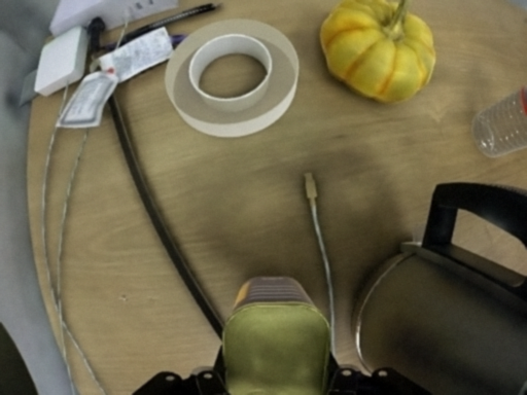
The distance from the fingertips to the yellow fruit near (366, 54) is 10 inches.
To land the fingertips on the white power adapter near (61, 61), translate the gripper 10 inches left, 11 inches up and 2 inches forward.
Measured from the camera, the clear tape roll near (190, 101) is 8 inches away.
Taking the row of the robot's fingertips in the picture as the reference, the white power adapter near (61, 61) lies above it.
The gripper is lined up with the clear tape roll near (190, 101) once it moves 3 inches left and 8 inches up.
